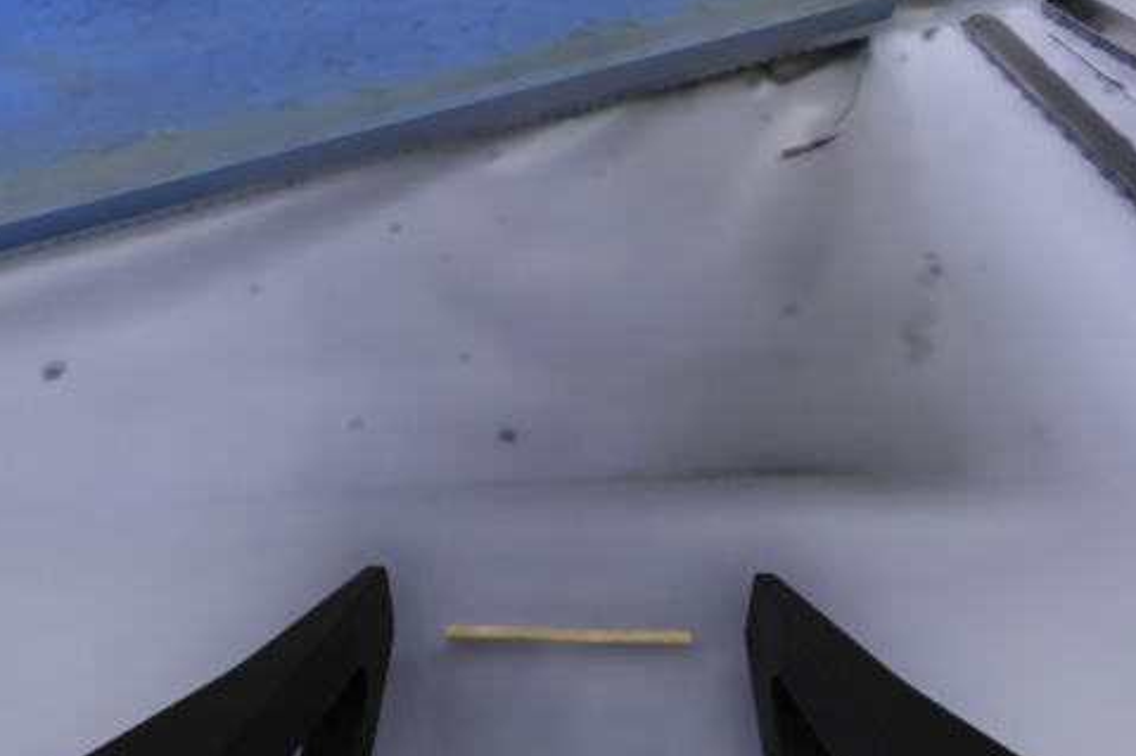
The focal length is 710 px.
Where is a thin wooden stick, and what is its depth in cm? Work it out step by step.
Pixel: (579, 636)
Edge pixels: (446, 632), (690, 636)
Size in the image = √((690 - 446)² + (636 - 632)²) = 244 px
Actual size ≈ 4.1 cm
Depth = focal length · actual size / size in the image = 710 · 4.1 / 244 = 11.9 cm
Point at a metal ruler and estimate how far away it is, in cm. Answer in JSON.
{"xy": [1054, 95], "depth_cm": 15.8}
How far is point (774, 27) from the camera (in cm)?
16.2
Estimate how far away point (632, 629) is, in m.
0.120
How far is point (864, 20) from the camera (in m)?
0.168
